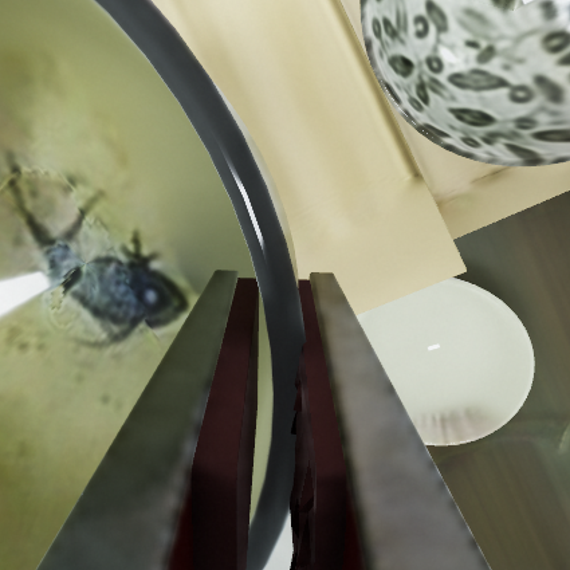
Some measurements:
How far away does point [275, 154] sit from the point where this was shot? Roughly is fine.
20 centimeters or so.
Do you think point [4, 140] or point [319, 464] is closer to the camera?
Point [319, 464] is in front.
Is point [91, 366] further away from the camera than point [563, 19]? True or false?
false
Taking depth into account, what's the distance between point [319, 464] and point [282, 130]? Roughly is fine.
Somewhere around 17 centimeters.
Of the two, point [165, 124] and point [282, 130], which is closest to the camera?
Point [165, 124] is nearer the lens.
